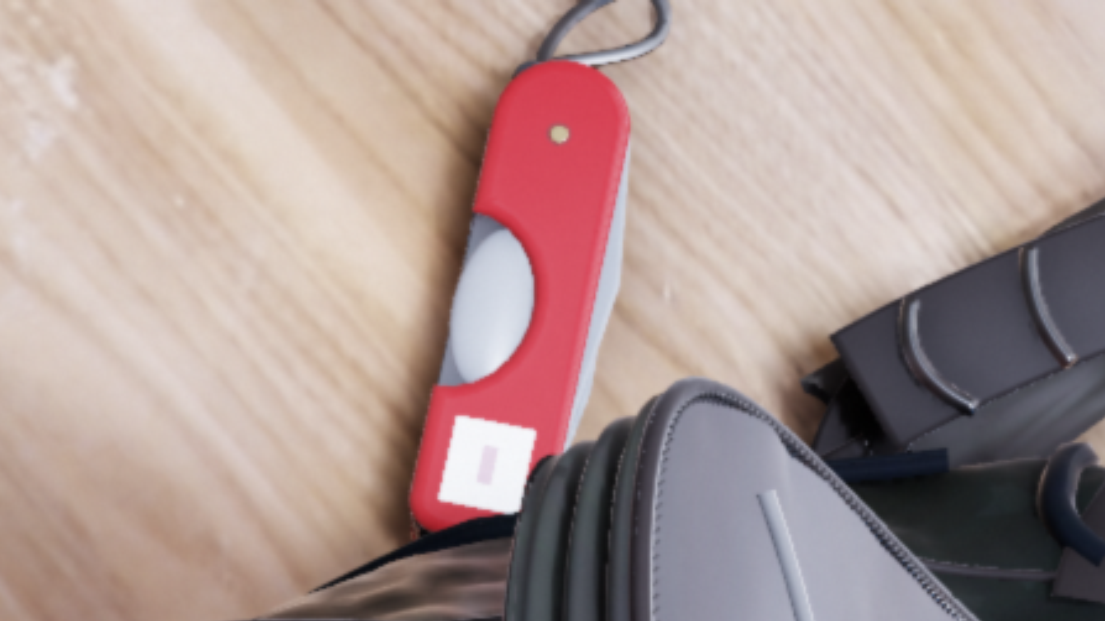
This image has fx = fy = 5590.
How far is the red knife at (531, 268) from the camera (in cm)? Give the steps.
Physical size ≈ 3.5 cm
Edges: (465, 254), (617, 287)
Apparent size = √((617 − 465)² + (287 − 254)²) = 156 px
Distance = focal length × physical size / apparent size = 5590 × 3.5 / 156 = 125.4 cm
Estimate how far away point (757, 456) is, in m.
0.96
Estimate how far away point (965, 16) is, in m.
1.28
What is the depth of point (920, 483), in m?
1.17
